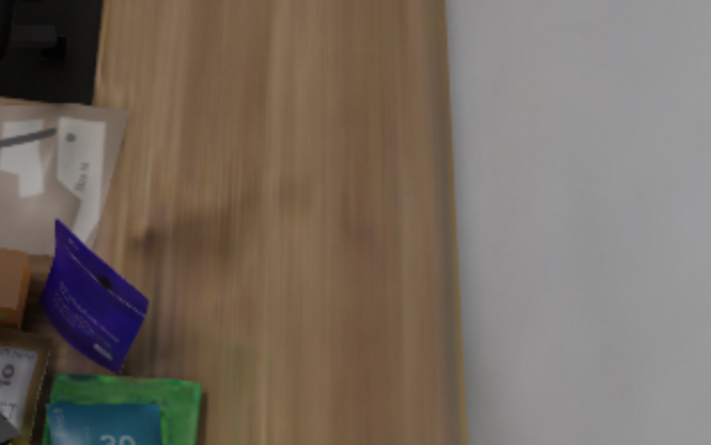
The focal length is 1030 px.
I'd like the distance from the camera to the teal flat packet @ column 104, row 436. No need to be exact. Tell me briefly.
About 103cm.

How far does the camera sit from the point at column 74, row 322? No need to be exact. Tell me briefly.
Roughly 106cm from the viewpoint.

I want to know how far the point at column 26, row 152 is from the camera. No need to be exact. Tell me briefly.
116cm or so.

